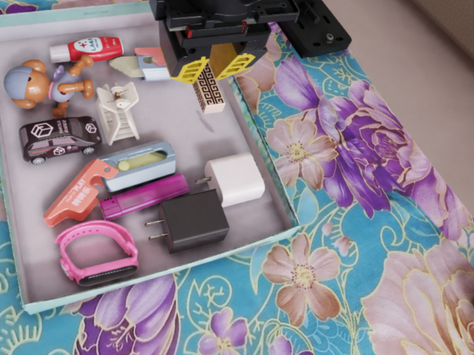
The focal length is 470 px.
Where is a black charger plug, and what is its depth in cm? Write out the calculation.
Pixel: (206, 223)
Edges: (179, 196), (192, 248)
Size in pixels = √((192 − 179)² + (248 − 196)²) = 54 px
True size ≈ 4.6 cm
Depth = focal length × true size / size in pixels = 470 × 4.6 / 54 = 40.0 cm
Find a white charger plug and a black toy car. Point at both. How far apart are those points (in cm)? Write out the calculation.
White charger plug: at (235, 171), depth ≈ 42.9 cm
Black toy car: at (41, 139), depth ≈ 40.8 cm
Difference across the image ≈ 17.3 cm
Depth difference = 42.9 − 40.8 = 2.1 cm
Total distance = √(difference across the image² + depth difference²) = √(17.3² + 2.1²) = 17.4 cm
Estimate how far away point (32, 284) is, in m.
0.369
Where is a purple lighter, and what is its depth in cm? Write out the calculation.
Pixel: (127, 202)
Edges: (101, 211), (187, 182)
Size in pixels = √((187 − 101)² + (211 − 182)²) = 91 px
True size ≈ 8.1 cm
Depth = focal length × true size / size in pixels = 470 × 8.1 / 91 = 41.8 cm
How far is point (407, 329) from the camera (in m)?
0.411
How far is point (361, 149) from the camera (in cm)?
51.1
